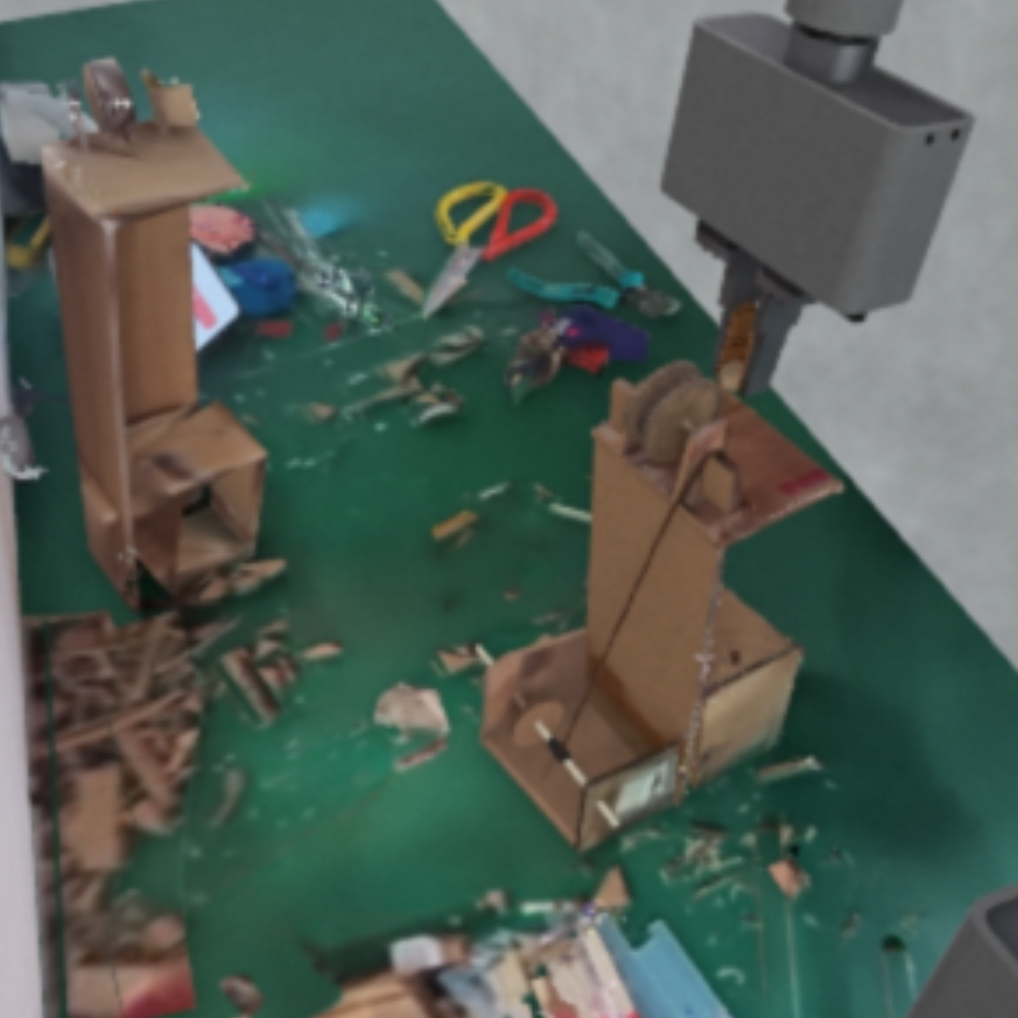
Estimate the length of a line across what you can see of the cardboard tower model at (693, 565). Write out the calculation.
True size ≈ 26.2 cm
Edges: (558, 828), (767, 423)
Size in pixels = √((767 − 558)² + (828 − 423)²) = 456 px
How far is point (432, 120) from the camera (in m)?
1.44
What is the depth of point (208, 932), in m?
0.69
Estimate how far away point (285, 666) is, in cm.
82.7
